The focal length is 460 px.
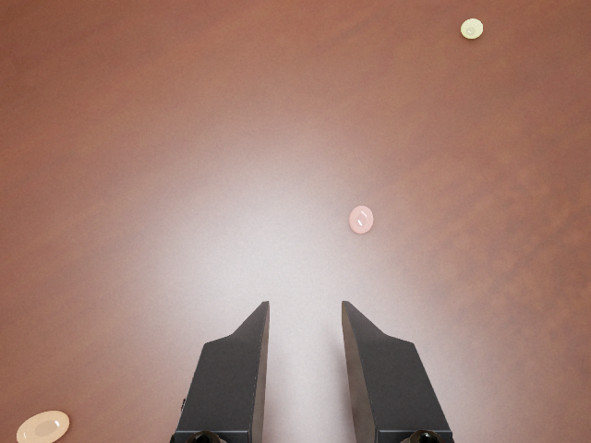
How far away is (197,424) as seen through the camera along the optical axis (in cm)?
7.6

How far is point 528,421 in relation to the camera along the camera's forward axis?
0.168m

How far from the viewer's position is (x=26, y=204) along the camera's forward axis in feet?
0.650

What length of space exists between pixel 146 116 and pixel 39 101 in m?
0.052

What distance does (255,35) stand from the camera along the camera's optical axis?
0.226 metres

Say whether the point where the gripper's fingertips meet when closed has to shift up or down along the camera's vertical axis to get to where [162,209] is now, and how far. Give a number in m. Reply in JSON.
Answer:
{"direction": "up", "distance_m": 0.031}

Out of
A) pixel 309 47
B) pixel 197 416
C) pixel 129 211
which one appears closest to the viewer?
pixel 197 416

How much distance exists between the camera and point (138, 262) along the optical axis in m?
0.189

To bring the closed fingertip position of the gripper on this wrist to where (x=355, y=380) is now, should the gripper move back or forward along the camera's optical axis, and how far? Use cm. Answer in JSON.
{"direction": "back", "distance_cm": 3.5}

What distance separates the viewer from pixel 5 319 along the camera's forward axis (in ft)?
0.598

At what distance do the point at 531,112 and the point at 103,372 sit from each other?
0.213 meters

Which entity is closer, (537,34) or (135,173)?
(135,173)

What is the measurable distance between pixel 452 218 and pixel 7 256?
0.611 ft

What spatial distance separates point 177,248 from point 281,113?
0.253 feet

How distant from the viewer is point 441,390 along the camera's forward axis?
17.2 cm

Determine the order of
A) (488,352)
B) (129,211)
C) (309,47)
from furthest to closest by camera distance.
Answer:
1. (309,47)
2. (129,211)
3. (488,352)

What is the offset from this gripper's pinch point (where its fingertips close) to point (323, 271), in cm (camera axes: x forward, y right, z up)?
(5.2, 0.9, 0.5)

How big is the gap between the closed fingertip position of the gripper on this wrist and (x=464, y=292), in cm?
8.0

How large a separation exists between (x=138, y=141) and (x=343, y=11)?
0.119 m

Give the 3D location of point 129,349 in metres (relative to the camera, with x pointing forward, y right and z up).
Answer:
(0.178, -0.064, -0.050)

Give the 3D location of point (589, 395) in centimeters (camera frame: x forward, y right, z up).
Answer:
(17.1, 10.9, -6.5)

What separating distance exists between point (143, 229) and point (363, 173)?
9.7 cm

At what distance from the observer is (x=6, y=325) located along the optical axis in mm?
181

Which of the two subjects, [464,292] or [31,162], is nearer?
[464,292]

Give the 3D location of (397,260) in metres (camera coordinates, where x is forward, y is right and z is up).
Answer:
(0.188, 0.042, -0.016)

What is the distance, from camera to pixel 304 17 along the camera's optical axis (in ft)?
0.750
